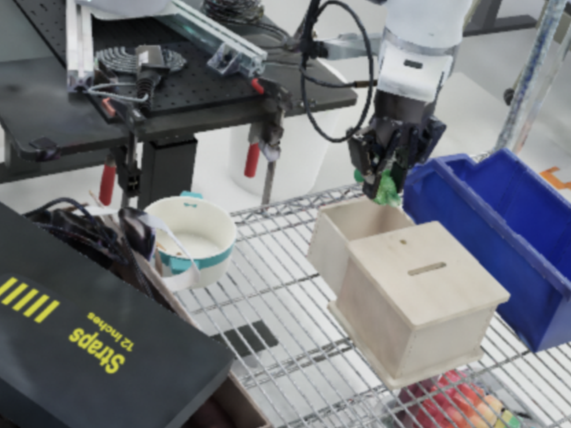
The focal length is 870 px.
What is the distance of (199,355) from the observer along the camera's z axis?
70.2 cm

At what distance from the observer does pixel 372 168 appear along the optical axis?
105.9 centimetres

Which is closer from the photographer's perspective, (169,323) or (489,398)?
(169,323)

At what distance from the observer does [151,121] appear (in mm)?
1340

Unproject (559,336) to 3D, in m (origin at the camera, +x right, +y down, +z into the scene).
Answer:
(0.356, 0.159, 1.132)

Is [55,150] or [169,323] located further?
[55,150]

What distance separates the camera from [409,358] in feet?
3.38

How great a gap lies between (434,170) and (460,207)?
7.0 centimetres

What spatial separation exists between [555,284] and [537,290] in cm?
4.4

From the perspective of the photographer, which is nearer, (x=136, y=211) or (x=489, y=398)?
(x=136, y=211)

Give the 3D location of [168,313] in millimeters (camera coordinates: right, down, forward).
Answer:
(-98, 82, 731)

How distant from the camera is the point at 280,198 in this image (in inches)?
98.67

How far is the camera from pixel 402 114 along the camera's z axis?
999mm

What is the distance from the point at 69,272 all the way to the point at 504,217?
0.75m

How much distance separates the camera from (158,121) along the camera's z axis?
1343mm

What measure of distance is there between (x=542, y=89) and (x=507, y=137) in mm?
1128

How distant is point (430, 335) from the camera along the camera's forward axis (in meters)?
1.02
